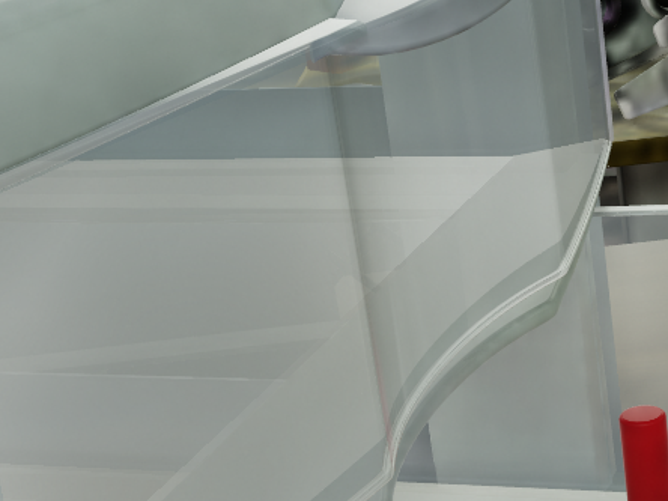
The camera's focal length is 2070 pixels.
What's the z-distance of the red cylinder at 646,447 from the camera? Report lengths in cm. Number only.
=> 44.3
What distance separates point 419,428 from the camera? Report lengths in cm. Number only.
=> 33.5
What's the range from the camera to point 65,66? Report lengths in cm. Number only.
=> 24.1
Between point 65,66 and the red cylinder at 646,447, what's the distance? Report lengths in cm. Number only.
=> 23.3
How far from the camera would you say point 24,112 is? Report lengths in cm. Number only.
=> 23.5
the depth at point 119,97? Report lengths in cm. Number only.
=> 24.6
